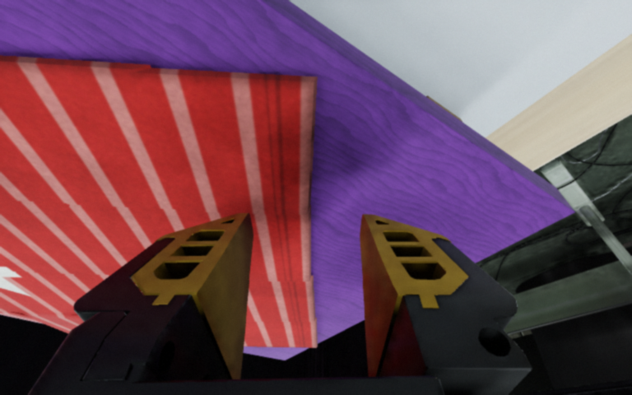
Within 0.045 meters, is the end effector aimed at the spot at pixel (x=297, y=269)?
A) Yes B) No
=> B
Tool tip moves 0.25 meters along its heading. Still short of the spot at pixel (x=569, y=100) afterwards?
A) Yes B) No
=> B
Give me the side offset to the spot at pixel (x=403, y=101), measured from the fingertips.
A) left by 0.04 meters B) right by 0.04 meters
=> B
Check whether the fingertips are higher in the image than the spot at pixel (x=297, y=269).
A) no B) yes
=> B
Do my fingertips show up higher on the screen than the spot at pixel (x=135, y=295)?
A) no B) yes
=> B
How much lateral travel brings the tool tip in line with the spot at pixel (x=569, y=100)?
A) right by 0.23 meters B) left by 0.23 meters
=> A
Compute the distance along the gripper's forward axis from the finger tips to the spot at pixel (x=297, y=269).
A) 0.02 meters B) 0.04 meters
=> B
